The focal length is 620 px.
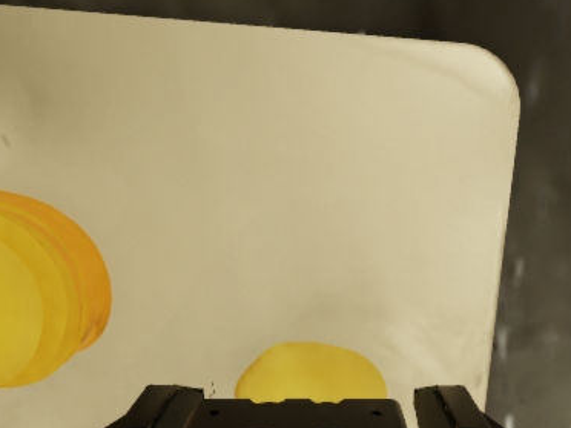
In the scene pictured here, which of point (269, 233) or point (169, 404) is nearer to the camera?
point (169, 404)

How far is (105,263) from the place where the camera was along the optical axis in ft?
0.642

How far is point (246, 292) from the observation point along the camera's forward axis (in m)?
0.193

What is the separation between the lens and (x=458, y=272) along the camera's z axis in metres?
0.188

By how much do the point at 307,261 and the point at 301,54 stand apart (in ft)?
0.205

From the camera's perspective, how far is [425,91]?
184mm

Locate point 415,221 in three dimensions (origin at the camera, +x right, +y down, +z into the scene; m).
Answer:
(0.040, 0.002, 0.188)

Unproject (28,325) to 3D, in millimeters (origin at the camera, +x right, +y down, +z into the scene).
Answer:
(-64, 28, 159)

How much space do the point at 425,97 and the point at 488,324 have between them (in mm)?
73

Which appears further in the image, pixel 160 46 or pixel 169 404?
pixel 160 46

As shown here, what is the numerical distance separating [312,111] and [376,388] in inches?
3.43

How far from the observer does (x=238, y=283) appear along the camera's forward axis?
0.193 metres

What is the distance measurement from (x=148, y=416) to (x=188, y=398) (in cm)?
2.8

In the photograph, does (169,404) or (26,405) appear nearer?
(169,404)

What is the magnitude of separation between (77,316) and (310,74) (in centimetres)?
9.6

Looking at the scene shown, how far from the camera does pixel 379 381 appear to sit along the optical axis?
0.613 ft

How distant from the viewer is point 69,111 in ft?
0.631

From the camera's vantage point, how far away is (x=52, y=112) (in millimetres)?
193

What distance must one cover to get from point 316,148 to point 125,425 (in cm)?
9.6

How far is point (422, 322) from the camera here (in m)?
0.190

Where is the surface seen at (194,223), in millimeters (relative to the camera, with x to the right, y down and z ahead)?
(-28, 3, 193)
